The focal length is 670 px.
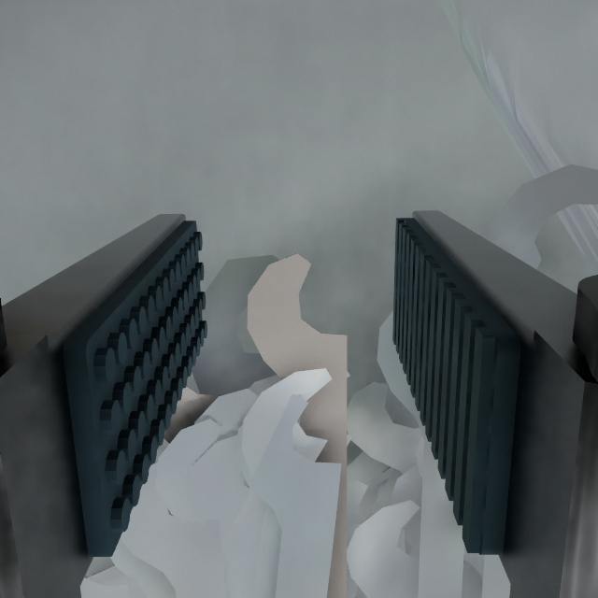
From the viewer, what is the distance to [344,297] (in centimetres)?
23.9

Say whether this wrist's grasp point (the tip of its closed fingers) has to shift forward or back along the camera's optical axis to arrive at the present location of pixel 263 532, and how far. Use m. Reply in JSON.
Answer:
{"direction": "forward", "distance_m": 0.047}

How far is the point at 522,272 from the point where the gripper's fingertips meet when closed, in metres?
0.048

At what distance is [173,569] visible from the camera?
16.0 cm

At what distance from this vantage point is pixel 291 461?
0.510ft

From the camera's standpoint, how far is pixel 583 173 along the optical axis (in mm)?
167

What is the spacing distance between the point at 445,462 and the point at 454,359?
14 millimetres

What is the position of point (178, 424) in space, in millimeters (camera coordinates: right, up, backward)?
(-29, -30, -162)

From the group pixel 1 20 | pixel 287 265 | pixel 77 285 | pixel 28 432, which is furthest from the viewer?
pixel 1 20

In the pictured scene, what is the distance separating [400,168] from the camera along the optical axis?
23.2 cm

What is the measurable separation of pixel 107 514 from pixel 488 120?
0.668 ft

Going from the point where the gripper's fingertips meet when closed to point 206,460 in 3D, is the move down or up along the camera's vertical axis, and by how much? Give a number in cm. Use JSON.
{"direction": "down", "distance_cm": 4.0}

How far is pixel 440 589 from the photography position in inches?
6.87

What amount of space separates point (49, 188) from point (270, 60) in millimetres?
89

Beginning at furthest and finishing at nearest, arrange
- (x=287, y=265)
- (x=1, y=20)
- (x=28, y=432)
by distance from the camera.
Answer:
1. (x=1, y=20)
2. (x=287, y=265)
3. (x=28, y=432)

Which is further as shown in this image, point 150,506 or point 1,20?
point 1,20

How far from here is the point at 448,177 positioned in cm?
23.2

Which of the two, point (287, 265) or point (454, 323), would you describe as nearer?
point (454, 323)

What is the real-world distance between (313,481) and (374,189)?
11.5 centimetres

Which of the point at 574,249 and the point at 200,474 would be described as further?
the point at 574,249

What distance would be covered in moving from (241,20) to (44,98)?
0.073 m

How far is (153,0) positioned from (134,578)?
7.16 inches

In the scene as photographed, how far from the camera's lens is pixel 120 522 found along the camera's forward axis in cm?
6.3

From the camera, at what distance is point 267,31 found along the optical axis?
227 millimetres

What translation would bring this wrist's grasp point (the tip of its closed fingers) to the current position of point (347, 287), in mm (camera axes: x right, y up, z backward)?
(17, 1, -124)

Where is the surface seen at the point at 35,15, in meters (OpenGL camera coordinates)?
(-0.090, 0.097, -0.228)

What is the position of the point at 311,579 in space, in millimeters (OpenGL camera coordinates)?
(3, -67, -160)
